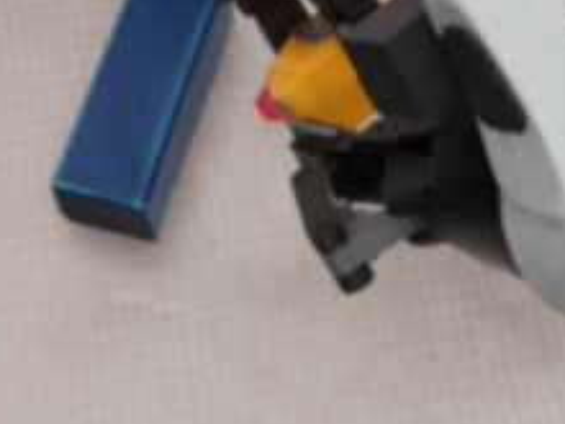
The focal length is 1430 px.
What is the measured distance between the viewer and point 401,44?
37.2 centimetres

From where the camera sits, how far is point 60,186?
0.78 metres

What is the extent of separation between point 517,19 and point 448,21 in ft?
0.06

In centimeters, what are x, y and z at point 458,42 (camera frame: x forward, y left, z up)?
(36.3, -4.5, 4.3)

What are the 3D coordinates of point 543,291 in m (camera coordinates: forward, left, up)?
(0.394, -0.072, -0.022)

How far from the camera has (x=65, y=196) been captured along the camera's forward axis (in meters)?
0.78

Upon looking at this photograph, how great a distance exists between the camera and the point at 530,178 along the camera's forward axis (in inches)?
14.50

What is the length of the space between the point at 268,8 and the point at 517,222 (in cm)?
29.2

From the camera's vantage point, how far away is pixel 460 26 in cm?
36.0

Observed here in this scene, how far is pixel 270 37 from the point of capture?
2.144ft

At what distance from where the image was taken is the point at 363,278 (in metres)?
0.46

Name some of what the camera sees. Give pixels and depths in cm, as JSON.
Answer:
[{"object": "blue box", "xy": [168, 16], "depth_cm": 82.0}]

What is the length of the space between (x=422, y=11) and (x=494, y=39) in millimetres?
28

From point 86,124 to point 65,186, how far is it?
0.04m

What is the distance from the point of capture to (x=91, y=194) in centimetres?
77.2
